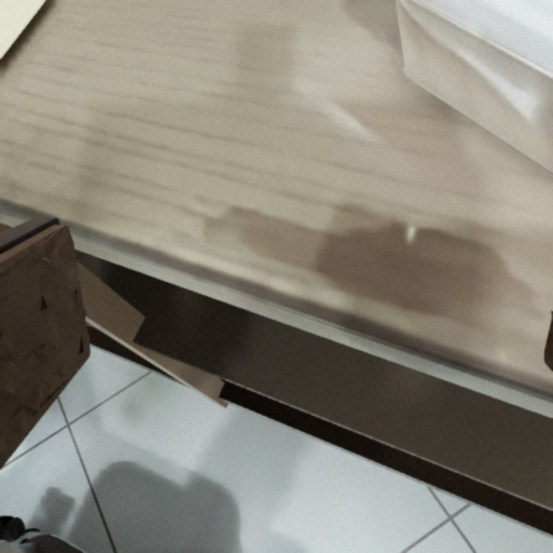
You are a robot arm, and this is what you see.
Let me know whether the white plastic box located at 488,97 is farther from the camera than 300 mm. No
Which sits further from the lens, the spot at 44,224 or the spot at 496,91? spot at 496,91
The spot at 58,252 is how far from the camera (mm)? 74
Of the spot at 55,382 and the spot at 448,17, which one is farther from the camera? spot at 448,17
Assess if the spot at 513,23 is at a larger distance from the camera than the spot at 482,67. No
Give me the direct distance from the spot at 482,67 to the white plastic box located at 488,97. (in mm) 13
